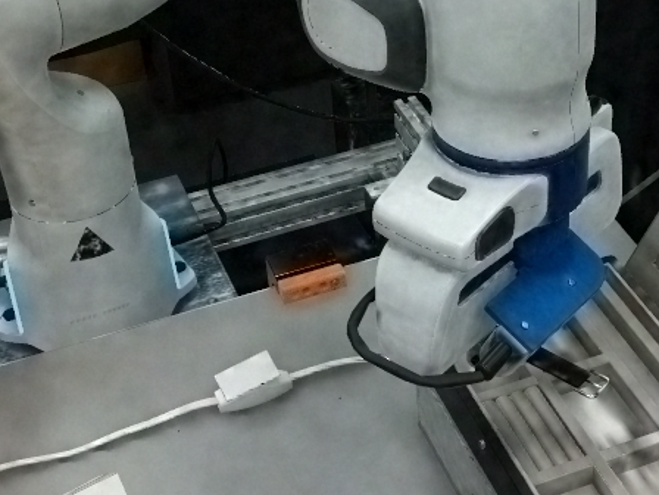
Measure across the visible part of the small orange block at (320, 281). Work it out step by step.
Physical span: about 5.8 cm
Endpoints: (279, 293), (345, 274)
Apparent span = sqrt((345 - 279)^2 + (293 - 274)^2) = 69 px
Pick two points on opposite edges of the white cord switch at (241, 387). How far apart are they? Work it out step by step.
Physical span: about 5.1 cm
Endpoints: (217, 400), (278, 369)
Apparent span = sqrt((278 - 217)^2 + (400 - 369)^2) = 68 px
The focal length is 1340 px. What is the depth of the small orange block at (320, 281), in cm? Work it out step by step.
Distance = focal length * physical span / apparent span = 1340 * 5.8 / 69 = 112.6 cm
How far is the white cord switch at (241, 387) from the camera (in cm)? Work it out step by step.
Distance = focal length * physical span / apparent span = 1340 * 5.1 / 68 = 100.5 cm
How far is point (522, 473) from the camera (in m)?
0.810
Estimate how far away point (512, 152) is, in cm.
70.3
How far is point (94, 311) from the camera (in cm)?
119.0
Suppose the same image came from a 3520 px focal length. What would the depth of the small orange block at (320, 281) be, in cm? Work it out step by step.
Distance = focal length * physical span / apparent span = 3520 * 5.8 / 69 = 295.9 cm
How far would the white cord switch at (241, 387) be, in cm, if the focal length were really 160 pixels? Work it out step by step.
Distance = focal length * physical span / apparent span = 160 * 5.1 / 68 = 12.0 cm
